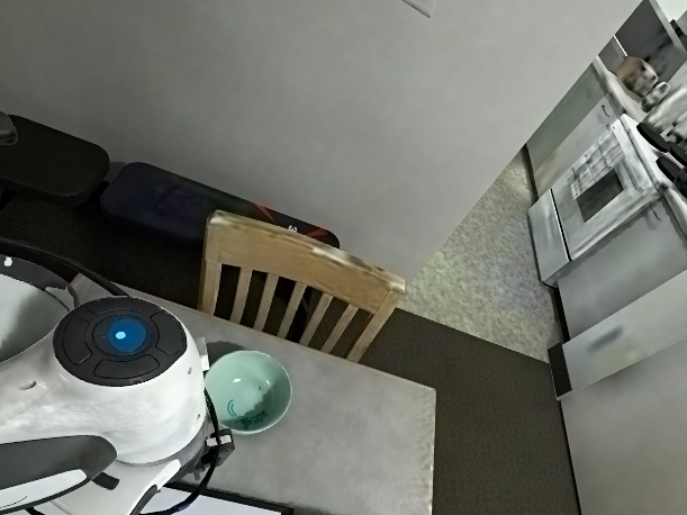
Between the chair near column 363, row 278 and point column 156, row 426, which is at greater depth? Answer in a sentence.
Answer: Out of the chair near column 363, row 278 and point column 156, row 426, the one further from the camera is the chair near column 363, row 278.
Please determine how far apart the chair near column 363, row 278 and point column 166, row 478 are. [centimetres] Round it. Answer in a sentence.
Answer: Measured in 3D, the distance from the chair near column 363, row 278 to point column 166, row 478 is 58 centimeters.
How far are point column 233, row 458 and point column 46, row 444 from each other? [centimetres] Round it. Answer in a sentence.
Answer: The distance of point column 233, row 458 from point column 46, row 444 is about 48 centimeters.
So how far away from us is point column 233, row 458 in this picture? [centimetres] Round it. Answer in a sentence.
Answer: The estimated depth of point column 233, row 458 from the camera is 66 centimeters.
